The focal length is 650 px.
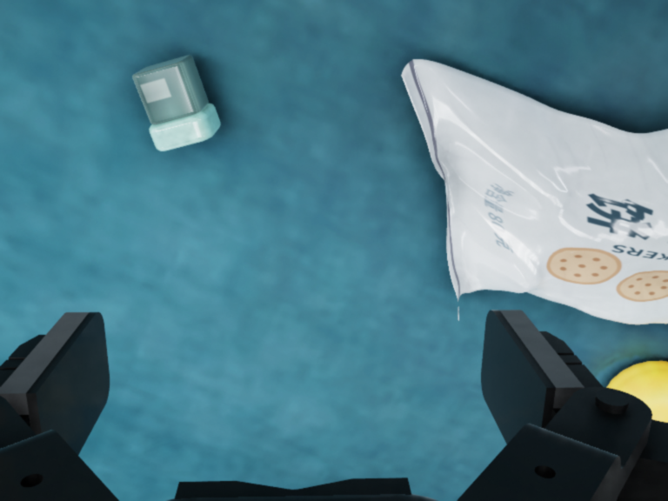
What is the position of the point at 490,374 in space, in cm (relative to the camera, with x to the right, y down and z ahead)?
(3.5, 2.8, 14.5)

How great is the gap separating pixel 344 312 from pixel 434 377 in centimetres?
6.0

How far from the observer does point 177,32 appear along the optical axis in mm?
268

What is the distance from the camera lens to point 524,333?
0.132 meters

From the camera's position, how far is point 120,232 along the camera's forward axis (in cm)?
31.0

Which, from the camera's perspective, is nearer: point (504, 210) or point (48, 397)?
point (48, 397)

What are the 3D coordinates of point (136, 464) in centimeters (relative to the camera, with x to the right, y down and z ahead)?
(-11.4, 12.3, 37.6)

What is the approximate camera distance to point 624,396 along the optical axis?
0.104 meters

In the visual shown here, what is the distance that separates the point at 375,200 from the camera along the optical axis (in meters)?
0.295

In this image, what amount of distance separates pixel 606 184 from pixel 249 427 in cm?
22.2

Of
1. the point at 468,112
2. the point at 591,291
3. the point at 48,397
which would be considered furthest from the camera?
the point at 591,291

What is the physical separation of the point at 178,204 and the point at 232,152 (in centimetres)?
3.7

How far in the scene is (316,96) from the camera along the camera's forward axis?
27.6 centimetres

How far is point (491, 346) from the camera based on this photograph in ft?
0.471

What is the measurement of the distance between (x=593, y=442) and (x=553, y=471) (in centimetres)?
1.8

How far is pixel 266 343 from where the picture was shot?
1.094ft
